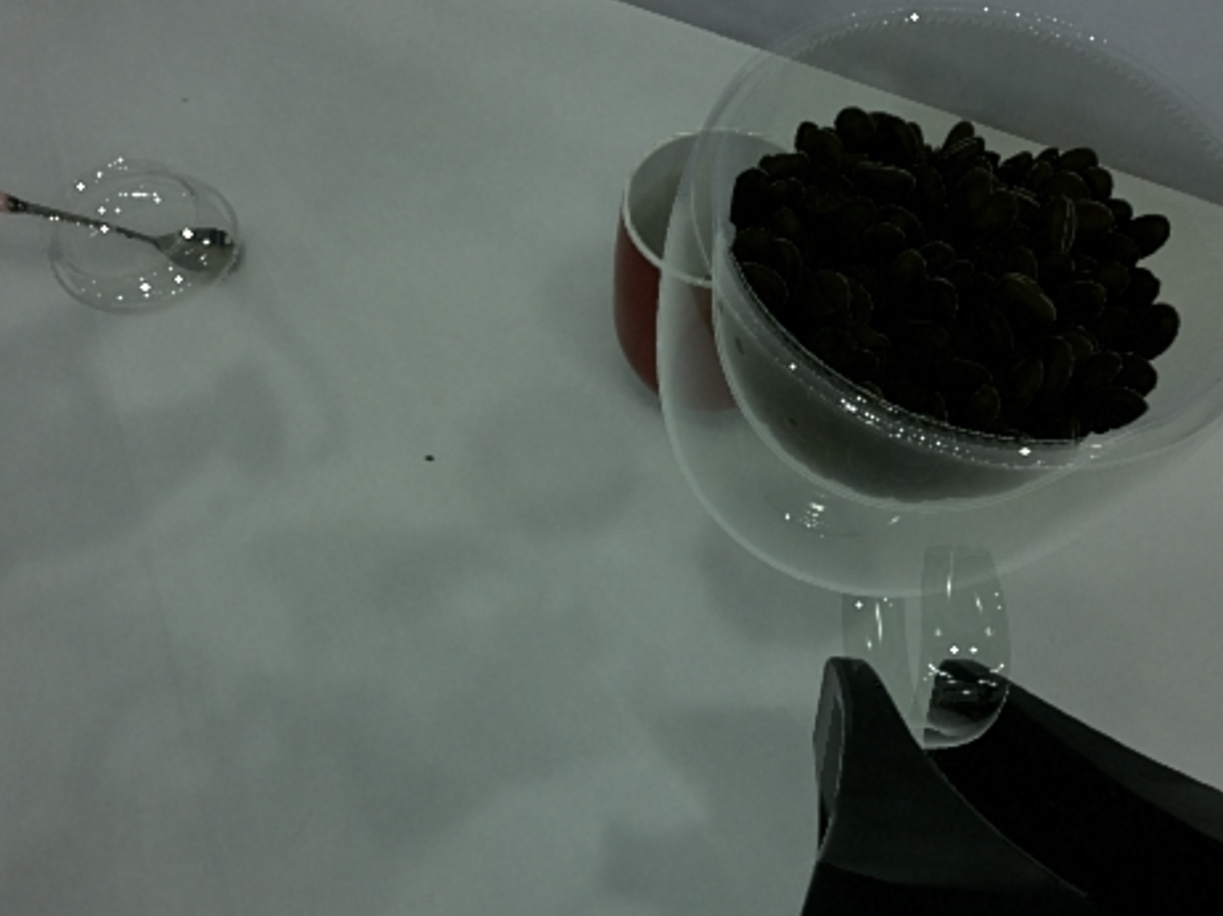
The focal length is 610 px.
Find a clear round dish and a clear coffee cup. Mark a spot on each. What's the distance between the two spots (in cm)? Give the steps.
Clear round dish: pixel (112, 260), depth ~ 32.5 cm
Clear coffee cup: pixel (782, 469), depth ~ 9.2 cm
Gap in the image plane ~ 34.5 cm
Depth gap = 32.5 - 9.2 = 23.3 cm
Total distance = sqrt(gap in the image plane**2 + depth gap**2) = sqrt(34.5**2 + 23.3**2) = 41.6 cm
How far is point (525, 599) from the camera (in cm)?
27.6
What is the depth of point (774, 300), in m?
0.10
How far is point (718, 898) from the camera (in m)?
0.24
